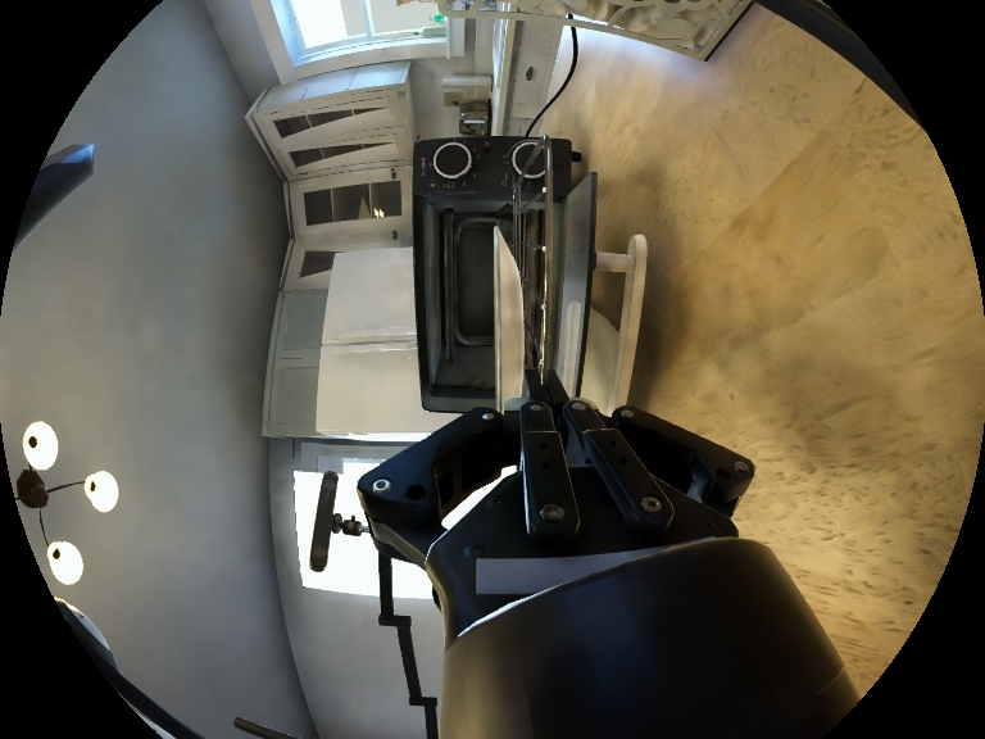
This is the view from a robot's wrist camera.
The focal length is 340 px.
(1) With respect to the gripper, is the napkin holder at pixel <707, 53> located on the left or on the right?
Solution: right
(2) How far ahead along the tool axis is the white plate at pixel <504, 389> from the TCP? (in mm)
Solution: approximately 20 millimeters
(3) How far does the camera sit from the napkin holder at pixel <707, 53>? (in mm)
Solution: approximately 107 millimeters
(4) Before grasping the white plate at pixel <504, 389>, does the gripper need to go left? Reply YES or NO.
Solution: YES
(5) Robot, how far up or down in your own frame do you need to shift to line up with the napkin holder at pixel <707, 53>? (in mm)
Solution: 202 millimeters up
